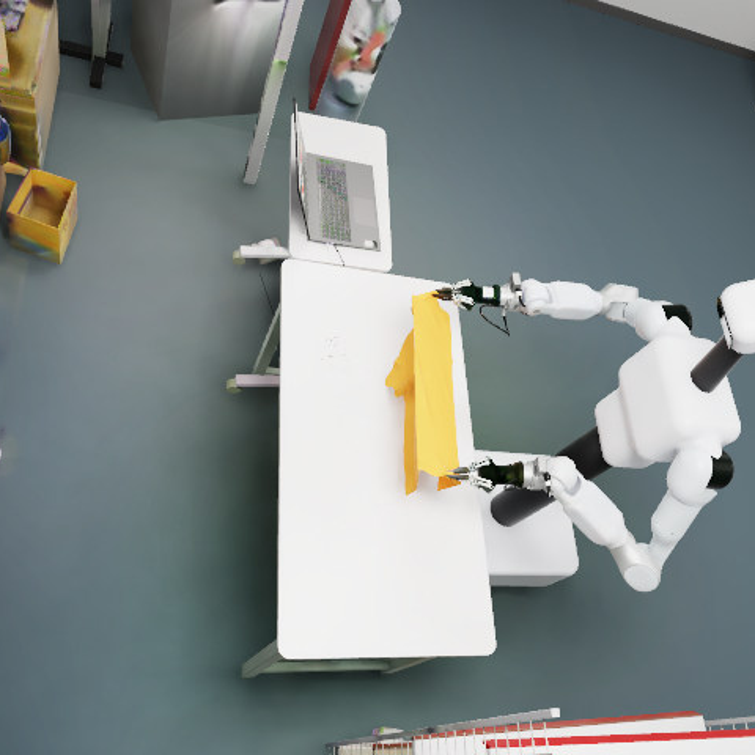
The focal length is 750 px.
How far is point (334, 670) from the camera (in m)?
2.55
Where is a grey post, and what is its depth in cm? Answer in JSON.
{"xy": [274, 81], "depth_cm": 293.8}
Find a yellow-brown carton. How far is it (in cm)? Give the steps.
Position in the image: (47, 232)
Edges: (28, 252), (56, 174)
Size in pixels = √((56 - 28)² + (252 - 174)²) = 83 px
Physical size ≈ 31.6 cm
Depth = focal length × physical size / size in pixels = 750 × 31.6 / 83 = 285.5 cm
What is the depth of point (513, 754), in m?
1.52
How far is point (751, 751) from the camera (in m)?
1.71
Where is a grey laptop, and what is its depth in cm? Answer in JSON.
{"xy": [340, 198], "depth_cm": 256.5}
